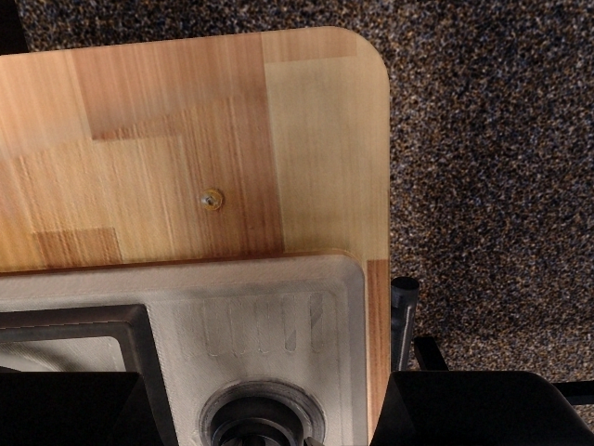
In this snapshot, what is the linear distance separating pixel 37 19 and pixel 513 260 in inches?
32.88

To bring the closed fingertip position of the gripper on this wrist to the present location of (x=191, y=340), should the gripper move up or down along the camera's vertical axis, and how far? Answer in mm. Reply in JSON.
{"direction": "up", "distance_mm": 36}

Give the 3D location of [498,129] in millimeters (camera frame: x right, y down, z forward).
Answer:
(312, -144, 661)

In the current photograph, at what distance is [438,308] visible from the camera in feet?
2.541

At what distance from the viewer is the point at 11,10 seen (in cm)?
59.1

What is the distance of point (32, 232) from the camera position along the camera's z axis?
15.2 cm

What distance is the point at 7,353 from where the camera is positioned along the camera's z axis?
0.156 m

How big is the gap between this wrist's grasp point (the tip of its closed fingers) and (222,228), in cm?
7.9

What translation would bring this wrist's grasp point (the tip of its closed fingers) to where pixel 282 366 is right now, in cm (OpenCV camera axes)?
(0.3, -2.6, 0.8)

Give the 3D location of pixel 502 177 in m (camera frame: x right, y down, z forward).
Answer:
(0.331, -0.074, 0.688)

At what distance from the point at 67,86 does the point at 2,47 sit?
1.868 ft

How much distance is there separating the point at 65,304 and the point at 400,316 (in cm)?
15.1

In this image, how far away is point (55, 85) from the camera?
0.135 metres

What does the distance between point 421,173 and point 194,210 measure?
0.591 metres

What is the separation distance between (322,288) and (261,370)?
1.61 inches

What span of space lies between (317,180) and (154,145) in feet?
0.182

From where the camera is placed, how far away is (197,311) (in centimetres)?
14.9

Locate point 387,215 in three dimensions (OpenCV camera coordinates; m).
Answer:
(0.032, -0.003, 0.149)

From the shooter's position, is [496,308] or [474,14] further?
[496,308]

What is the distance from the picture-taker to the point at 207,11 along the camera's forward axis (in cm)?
60.5

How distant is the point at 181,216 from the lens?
0.492 feet

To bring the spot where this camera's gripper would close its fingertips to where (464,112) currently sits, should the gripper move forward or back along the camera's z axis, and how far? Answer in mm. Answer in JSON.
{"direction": "forward", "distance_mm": 503}

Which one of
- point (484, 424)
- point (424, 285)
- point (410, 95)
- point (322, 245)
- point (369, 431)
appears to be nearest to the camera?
point (484, 424)

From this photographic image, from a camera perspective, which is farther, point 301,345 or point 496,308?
point 496,308

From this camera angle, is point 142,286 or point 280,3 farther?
point 280,3

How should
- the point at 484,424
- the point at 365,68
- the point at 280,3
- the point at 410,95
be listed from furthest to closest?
the point at 410,95 > the point at 280,3 > the point at 365,68 > the point at 484,424

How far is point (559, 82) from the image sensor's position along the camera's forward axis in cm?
63.6
